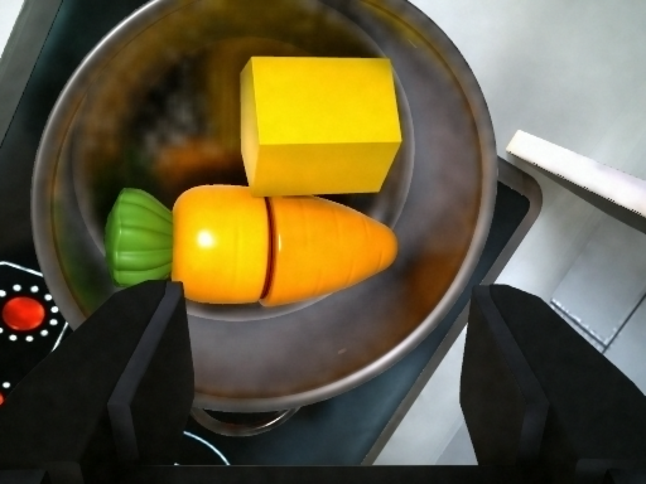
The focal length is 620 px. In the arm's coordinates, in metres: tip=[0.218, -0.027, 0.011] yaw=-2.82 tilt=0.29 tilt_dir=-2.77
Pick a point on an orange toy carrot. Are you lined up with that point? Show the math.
Orange toy carrot: pixel (348, 246)
Where the gripper would land: (249, 195)
Error right in the picture: about 0.028 m
Error up in the picture: about -0.017 m
Picture right, in the arm's axes = (cos(yaw), sin(yaw)) = (cos(-2.82), sin(-2.82)) = (-0.949, -0.316)
Picture up, in the arm's axes = (-sin(yaw), cos(yaw)) = (0.316, -0.949)
Move = error right * picture right + error up * picture up = 0.028 * (-0.949, -0.316) + (-0.017) * (0.316, -0.949) = (-0.032, 0.007) m
Goal = tip + move = (0.218, -0.027) + (-0.032, 0.007) = (0.186, -0.020) m
Length of the move = sqrt((-0.032)^2 + 0.007^2) = 0.033 m
Lined up (within 0.02 m)? 0.033 >= 0.02, so no
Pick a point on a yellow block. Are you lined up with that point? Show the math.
Yellow block: pixel (295, 112)
Where the gripper would land: (249, 195)
Error right in the picture: about 0.012 m
Error up in the picture: about 0.026 m
Picture right, in the arm's axes = (cos(yaw), sin(yaw)) = (cos(-2.82), sin(-2.82)) = (-0.949, -0.316)
Picture up, in the arm's axes = (-sin(yaw), cos(yaw)) = (0.316, -0.949)
Move = error right * picture right + error up * picture up = 0.012 * (-0.949, -0.316) + 0.026 * (0.316, -0.949) = (-0.003, -0.028) m
Goal = tip + move = (0.218, -0.027) + (-0.003, -0.028) = (0.215, -0.055) m
Length of the move = sqrt((-0.003)^2 + (-0.028)^2) = 0.028 m
Lined up (within 0.02 m)? 0.028 >= 0.02, so no
